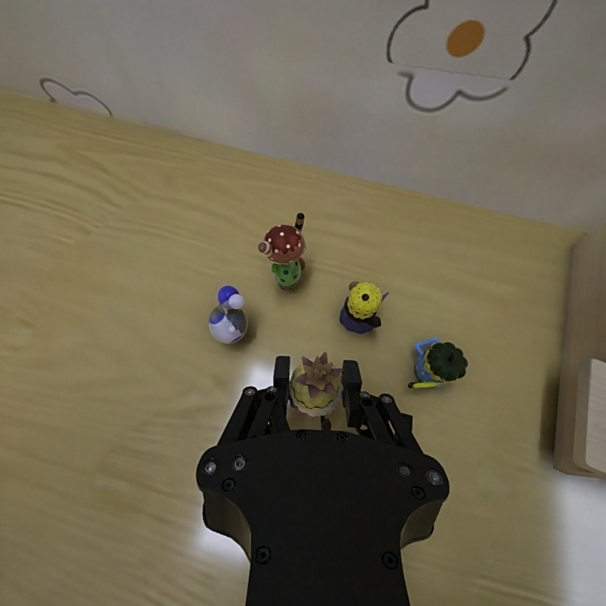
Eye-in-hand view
Prompt: how wide the blue gray figurine seen at column 234, row 329 is?
Response: About 0.024 m.

Prompt: The blue gray figurine seen at column 234, row 329 to the yellow figurine seen at column 316, row 387, how far?
Response: About 0.088 m, straight-line.

Prompt: please estimate depth for the red brown green figurine seen at column 282, row 248
Response: That's 0.208 m.

Prompt: Tell me the distance from the viewpoint to the blue gray figurine seen at column 234, row 329.
Response: 0.217 m.

